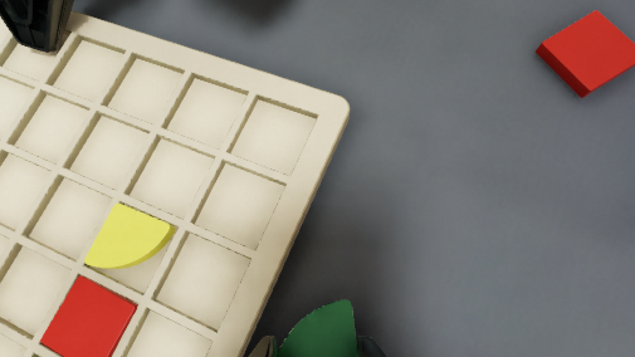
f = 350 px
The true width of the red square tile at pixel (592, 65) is 0.026 m.
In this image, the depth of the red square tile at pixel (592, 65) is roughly 0.125 m.
